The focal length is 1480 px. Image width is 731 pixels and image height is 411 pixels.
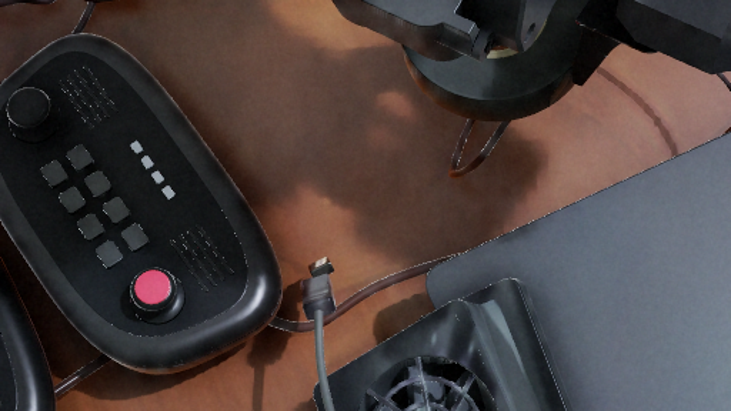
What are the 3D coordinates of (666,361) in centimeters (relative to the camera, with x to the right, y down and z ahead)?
(11.1, 5.8, 54.5)

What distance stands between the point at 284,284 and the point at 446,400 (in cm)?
11.0

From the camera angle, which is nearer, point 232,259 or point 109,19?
point 232,259

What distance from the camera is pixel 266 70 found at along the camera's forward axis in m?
0.645

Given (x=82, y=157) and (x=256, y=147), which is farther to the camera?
(x=256, y=147)

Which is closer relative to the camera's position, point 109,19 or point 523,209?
point 523,209

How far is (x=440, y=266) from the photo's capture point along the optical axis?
0.565 meters

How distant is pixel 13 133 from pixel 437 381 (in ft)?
0.676

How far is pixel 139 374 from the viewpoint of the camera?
613 mm

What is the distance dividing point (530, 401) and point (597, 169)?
5.10 inches

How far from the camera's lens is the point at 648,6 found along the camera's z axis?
0.442 meters

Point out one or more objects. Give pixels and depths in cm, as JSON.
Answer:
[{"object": "black game controller", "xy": [149, 277], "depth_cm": 56.5}]

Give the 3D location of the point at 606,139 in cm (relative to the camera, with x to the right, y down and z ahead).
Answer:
(10.1, -2.8, 61.8)

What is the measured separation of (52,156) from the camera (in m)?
0.600

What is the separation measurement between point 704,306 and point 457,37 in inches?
7.25

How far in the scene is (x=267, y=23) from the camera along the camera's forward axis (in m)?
0.651

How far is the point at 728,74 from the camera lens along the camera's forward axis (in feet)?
2.034

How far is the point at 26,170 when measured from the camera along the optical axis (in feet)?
1.962
